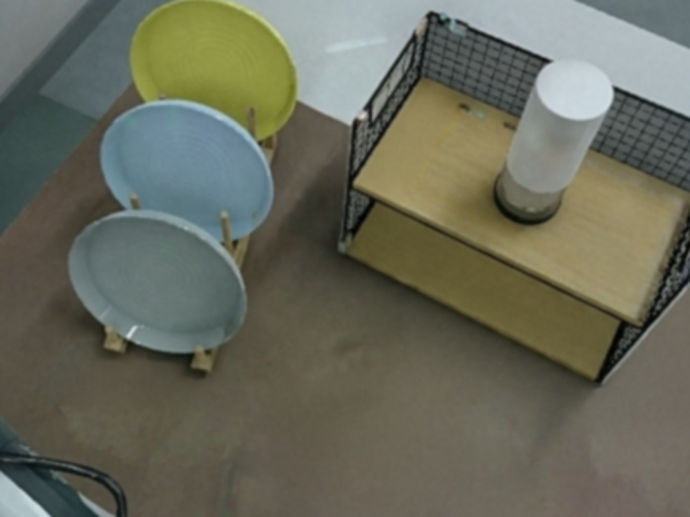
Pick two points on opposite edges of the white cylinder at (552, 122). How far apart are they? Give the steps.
True size ≈ 6.0 cm
Edges: (524, 108), (591, 142)
Apparent size = √((591 − 524)² + (142 − 108)²) = 75 px
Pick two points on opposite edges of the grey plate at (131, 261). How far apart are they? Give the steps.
True size ≈ 18.6 cm
Edges: (74, 239), (242, 322)
Apparent size = √((242 − 74)² + (322 − 239)²) = 187 px
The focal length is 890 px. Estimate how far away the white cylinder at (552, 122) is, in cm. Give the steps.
Depth = focal length × true size / apparent size = 890 × 6.0 / 75 = 71.2 cm
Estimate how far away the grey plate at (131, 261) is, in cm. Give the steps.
Depth = focal length × true size / apparent size = 890 × 18.6 / 187 = 88.5 cm
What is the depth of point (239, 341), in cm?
97.0
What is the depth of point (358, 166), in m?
0.900
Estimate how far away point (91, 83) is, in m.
2.115
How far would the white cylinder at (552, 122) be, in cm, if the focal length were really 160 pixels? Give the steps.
Depth = focal length × true size / apparent size = 160 × 6.0 / 75 = 12.8 cm
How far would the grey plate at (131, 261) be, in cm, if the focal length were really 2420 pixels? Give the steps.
Depth = focal length × true size / apparent size = 2420 × 18.6 / 187 = 240.7 cm
